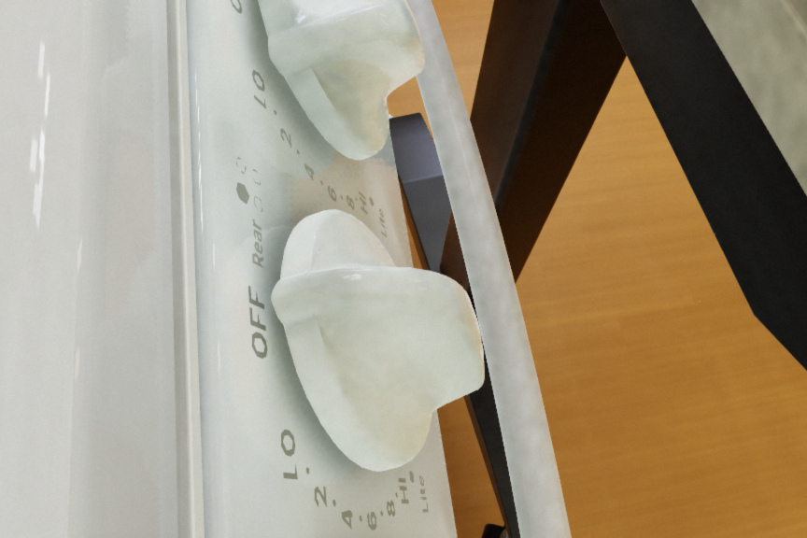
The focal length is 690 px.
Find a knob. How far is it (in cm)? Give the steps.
Position in the image: (365, 376)
Endpoints: (305, 394), (422, 270)
Size in pixels = √((422 - 305)² + (394 - 270)²) = 170 px
Real size ≈ 2.8 cm
Depth = focal length · real size / size in pixels = 690 · 2.8 / 170 = 11.4 cm
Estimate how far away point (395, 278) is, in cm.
11.2
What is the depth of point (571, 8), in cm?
38.7
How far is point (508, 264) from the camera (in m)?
0.261
